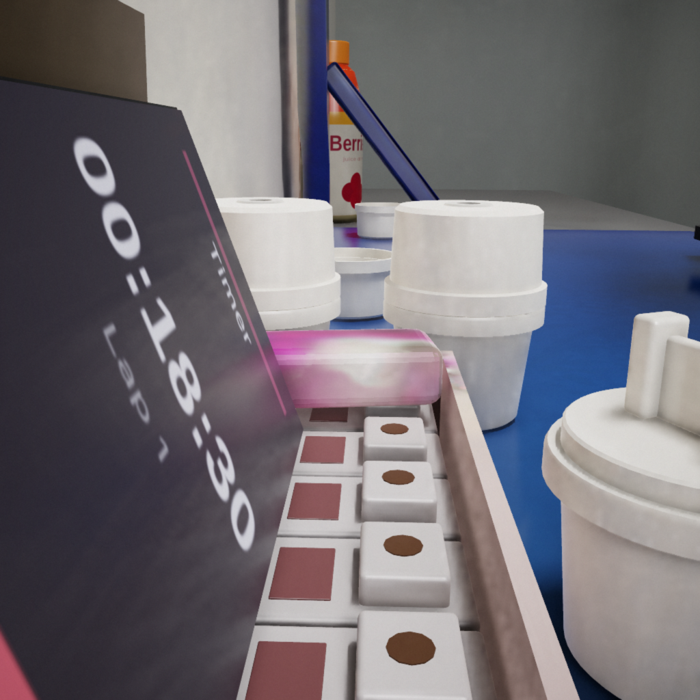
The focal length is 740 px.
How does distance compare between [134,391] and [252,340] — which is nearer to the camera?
[134,391]

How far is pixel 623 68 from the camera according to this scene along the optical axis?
1884 mm

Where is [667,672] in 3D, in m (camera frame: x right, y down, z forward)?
(0.047, 0.047, 0.109)

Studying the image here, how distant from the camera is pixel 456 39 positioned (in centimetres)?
187.6

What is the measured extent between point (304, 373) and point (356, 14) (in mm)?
1902

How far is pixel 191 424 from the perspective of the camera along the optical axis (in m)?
0.10

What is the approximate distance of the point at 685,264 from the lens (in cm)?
55.2

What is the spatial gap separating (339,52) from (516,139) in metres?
1.16

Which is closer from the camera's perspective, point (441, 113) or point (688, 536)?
point (688, 536)

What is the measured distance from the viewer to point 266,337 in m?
0.15

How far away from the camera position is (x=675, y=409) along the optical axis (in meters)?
0.12

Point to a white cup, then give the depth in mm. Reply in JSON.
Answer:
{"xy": [439, 246], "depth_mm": 209}

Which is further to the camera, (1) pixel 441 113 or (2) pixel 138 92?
(1) pixel 441 113

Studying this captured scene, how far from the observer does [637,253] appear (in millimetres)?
602

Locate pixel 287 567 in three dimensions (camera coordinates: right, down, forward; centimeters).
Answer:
(-1.0, 3.3, 11.4)

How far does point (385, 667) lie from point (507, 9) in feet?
6.61

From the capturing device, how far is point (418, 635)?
91 mm

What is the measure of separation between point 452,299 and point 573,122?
188.8 cm
